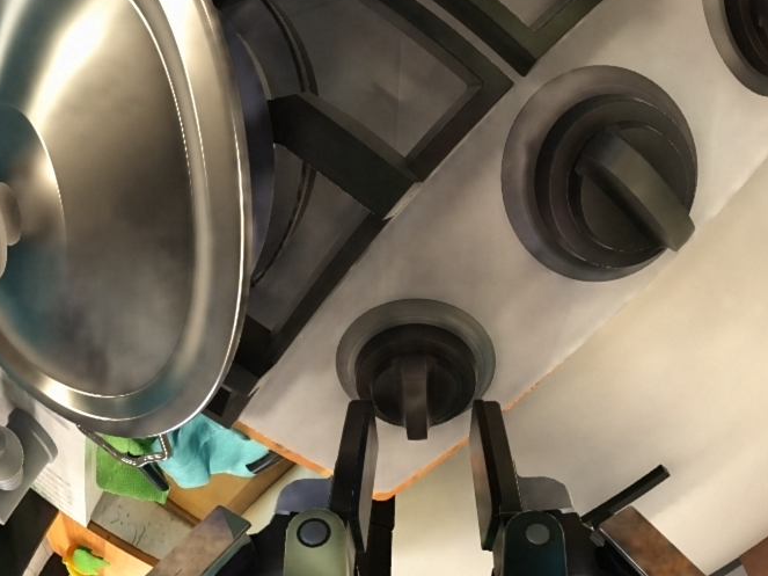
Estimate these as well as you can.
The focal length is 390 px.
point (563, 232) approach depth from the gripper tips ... 6 mm
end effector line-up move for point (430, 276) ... right 2 mm, then up 40 mm
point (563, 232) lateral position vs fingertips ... right 34 mm
